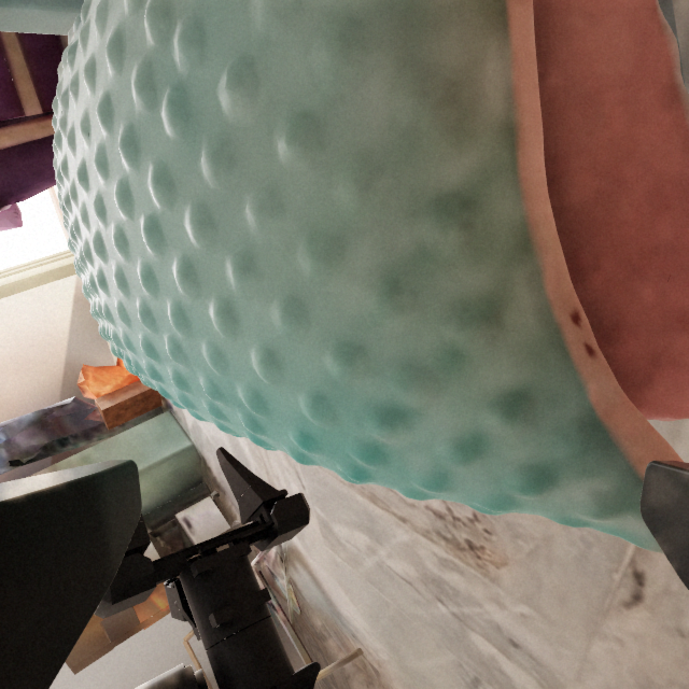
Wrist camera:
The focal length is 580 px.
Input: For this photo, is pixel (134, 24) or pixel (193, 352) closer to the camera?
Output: pixel (134, 24)
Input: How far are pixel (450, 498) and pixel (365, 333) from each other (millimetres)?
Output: 66 millimeters
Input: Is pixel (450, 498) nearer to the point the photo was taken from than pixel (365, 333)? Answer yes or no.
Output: no
